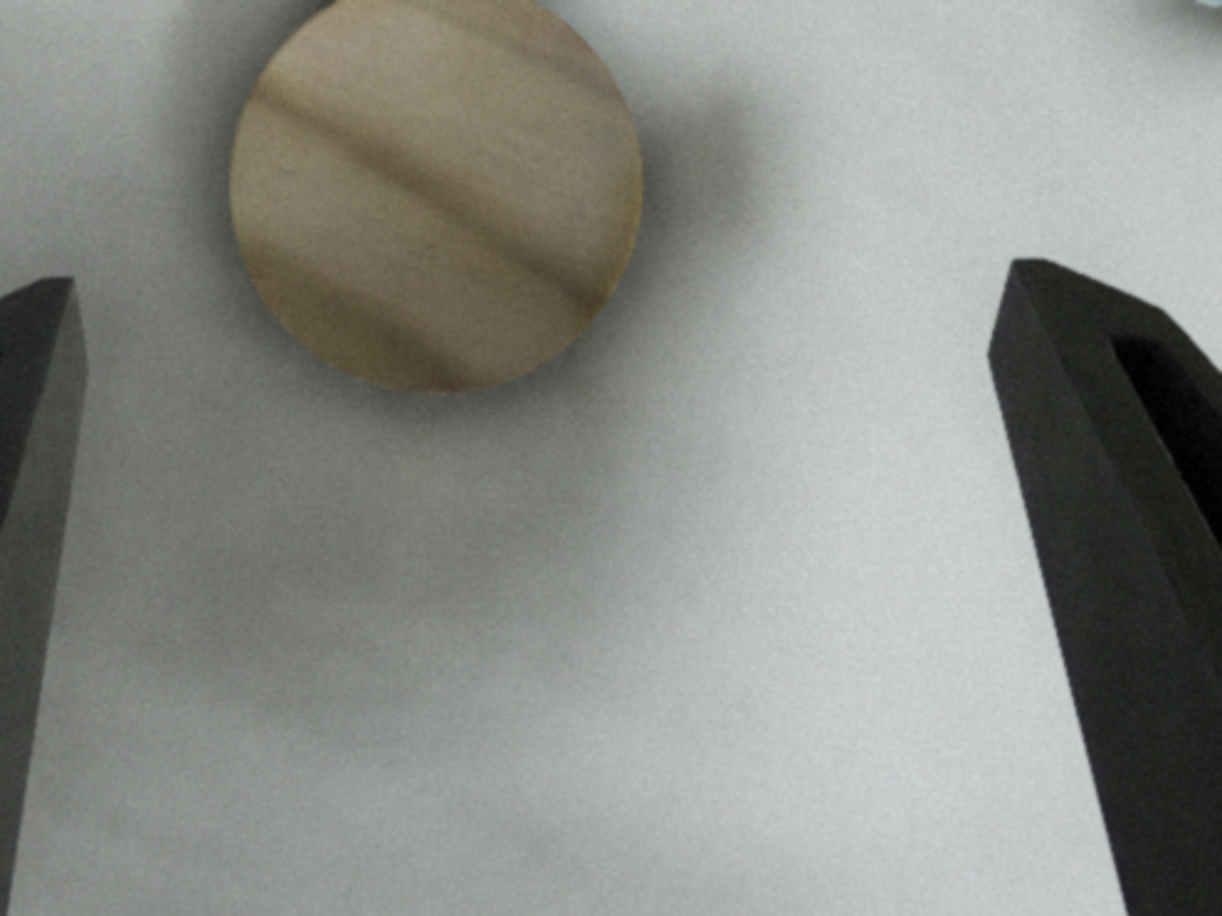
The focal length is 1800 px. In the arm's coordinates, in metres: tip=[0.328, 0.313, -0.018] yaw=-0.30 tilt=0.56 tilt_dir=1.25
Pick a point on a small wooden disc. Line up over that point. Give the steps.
Small wooden disc: at (413, 196)
Where the gripper would land: (532, 294)
Error right in the image ~ -0.010 m
Error up in the image ~ 0.007 m
Image right, in the arm's axes = (cos(yaw), sin(yaw)) = (cos(-0.30), sin(-0.30)) = (0.955, -0.296)
Image up, in the arm's axes = (-sin(yaw), cos(yaw)) = (0.296, 0.955)
Move = error right * image right + error up * image up = -0.010 * (0.955, -0.296) + 0.007 * (0.296, 0.955) = (-0.007, 0.010) m
New position = tip + move = (0.328, 0.313) + (-0.007, 0.010) = (0.321, 0.323) m
Length of the move = sqrt((-0.007)**2 + 0.010**2) = 0.012 m
Lined up to begin with (within 0.02 m)? 0.012 < 0.02, so yes
